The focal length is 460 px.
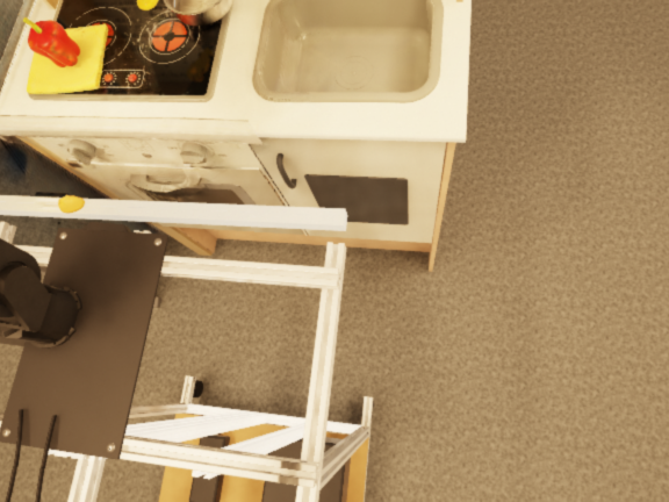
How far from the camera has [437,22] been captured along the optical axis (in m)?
0.597

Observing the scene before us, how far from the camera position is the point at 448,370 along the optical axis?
112.0 centimetres

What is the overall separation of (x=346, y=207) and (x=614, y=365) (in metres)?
0.759

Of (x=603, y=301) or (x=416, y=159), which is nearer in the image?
(x=416, y=159)

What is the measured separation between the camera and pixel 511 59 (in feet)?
4.387

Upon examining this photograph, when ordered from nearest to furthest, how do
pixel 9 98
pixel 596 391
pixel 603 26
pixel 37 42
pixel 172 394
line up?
pixel 37 42, pixel 9 98, pixel 596 391, pixel 172 394, pixel 603 26

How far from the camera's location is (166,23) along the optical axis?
0.668 meters

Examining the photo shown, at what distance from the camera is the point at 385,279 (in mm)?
1209

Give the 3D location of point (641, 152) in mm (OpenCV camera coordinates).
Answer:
(808, -258, 1199)

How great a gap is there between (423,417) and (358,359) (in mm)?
206

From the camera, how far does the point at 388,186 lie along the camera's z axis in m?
0.717

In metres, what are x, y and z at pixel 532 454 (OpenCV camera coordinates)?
(0.449, 0.462, 1.039)

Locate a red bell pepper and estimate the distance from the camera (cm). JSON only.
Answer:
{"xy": [56, 41], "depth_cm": 61.8}

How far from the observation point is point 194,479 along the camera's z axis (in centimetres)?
102.1

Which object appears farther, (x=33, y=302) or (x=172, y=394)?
(x=172, y=394)

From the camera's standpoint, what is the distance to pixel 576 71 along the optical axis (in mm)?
1295

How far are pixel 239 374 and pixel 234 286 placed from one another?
0.771 ft

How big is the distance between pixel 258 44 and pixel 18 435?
54.0cm
